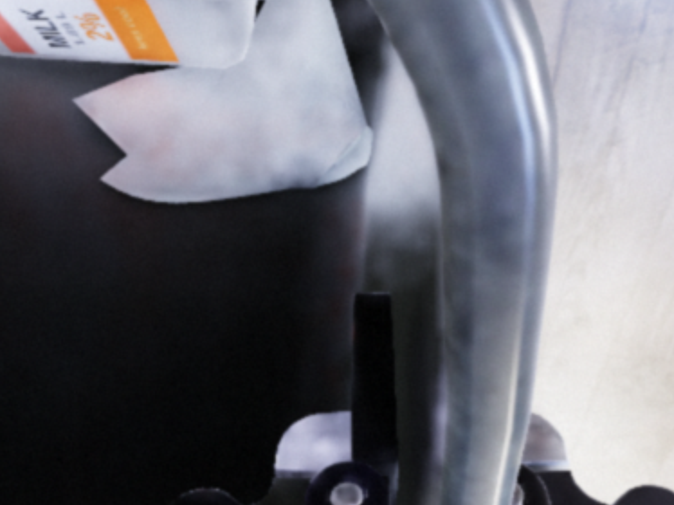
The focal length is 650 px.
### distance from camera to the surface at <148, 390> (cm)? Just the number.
25.9

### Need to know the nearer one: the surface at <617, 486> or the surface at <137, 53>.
surface at <137, 53>

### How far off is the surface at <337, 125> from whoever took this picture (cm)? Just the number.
34.6

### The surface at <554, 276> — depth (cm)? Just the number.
81.1

